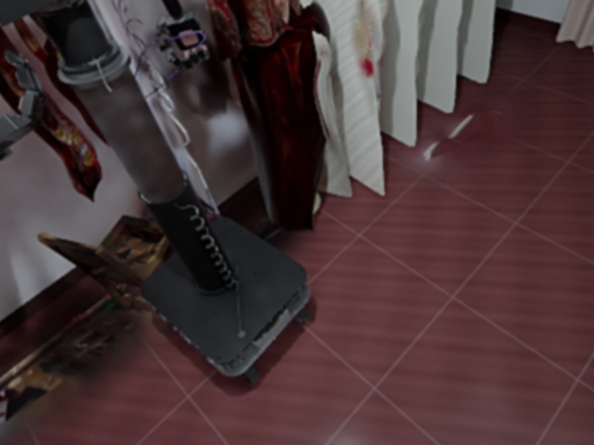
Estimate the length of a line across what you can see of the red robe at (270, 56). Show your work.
Real size ≈ 46.4 cm
Edges: (230, 69), (330, 37)
Size in the image = √((330 − 230)² + (69 − 37)²) = 105 px
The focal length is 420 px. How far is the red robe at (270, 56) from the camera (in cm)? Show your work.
Distance from the camera = focal length × real size ÷ size in the image = 420 × 46.4 ÷ 105 = 185.6 cm
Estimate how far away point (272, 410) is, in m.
1.82
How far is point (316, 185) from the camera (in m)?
2.19
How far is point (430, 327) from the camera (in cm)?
196.4
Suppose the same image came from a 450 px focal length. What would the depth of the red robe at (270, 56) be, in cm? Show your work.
Distance from the camera = focal length × real size ÷ size in the image = 450 × 46.4 ÷ 105 = 198.9 cm
